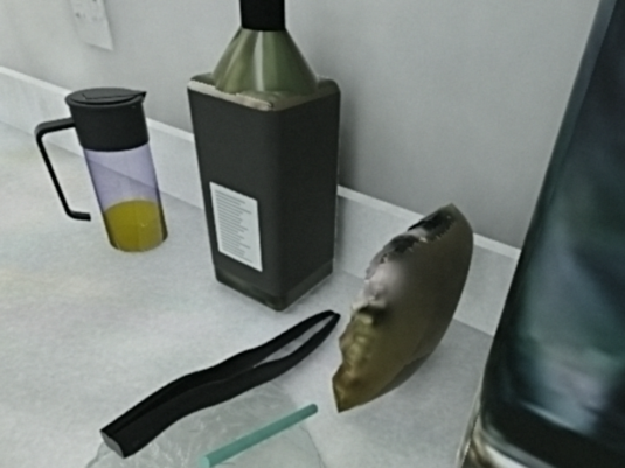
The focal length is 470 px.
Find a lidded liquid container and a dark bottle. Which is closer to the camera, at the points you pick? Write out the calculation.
Lidded liquid container: at (130, 175), depth: about 52.8 cm
Dark bottle: at (254, 173), depth: about 42.0 cm
Comparison: 42.0 < 52.8
Answer: dark bottle
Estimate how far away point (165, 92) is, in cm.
64.1
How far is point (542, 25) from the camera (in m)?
0.369
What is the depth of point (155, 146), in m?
0.676
